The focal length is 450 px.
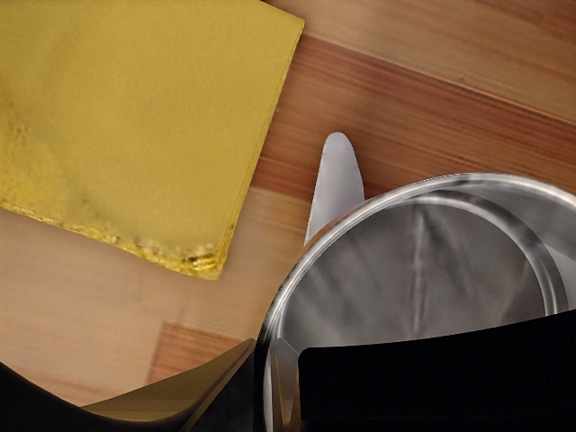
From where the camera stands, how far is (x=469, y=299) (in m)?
0.131

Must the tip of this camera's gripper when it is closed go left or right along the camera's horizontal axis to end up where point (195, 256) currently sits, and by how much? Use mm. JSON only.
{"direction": "left", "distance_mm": 29}

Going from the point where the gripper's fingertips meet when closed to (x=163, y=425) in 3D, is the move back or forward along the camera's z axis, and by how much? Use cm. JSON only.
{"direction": "back", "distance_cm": 7.6}

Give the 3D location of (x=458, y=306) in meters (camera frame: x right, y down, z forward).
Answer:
(0.050, 0.026, 0.131)

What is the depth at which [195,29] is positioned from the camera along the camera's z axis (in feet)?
0.525

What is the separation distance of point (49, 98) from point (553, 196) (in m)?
0.159

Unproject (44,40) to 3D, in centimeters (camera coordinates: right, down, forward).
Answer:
(-8.4, -6.1, 15.5)

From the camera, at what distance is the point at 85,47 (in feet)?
0.518

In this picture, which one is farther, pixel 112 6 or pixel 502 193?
pixel 112 6

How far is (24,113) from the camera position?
157 mm

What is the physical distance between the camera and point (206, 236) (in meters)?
0.169

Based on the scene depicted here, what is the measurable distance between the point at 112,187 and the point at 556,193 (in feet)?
0.460

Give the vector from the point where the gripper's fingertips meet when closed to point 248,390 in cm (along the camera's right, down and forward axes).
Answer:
(-0.2, 0.0, -2.6)

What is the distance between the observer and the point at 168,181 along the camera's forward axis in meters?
0.166

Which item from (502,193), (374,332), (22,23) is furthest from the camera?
(22,23)

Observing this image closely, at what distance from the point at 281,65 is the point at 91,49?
67mm

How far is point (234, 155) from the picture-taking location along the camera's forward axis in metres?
0.167

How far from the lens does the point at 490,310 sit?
13.3 centimetres

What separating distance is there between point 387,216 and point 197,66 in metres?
0.089

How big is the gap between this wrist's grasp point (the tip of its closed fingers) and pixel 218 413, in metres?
0.058

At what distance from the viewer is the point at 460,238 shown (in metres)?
0.129

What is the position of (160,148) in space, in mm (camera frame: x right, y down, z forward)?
(-47, -25, 164)

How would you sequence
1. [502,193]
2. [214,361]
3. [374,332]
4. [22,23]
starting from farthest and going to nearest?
1. [22,23]
2. [374,332]
3. [502,193]
4. [214,361]

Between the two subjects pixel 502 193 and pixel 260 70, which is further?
pixel 260 70

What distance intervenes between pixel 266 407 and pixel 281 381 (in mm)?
50

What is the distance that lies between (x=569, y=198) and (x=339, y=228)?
0.170ft

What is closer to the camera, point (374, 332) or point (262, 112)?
point (374, 332)
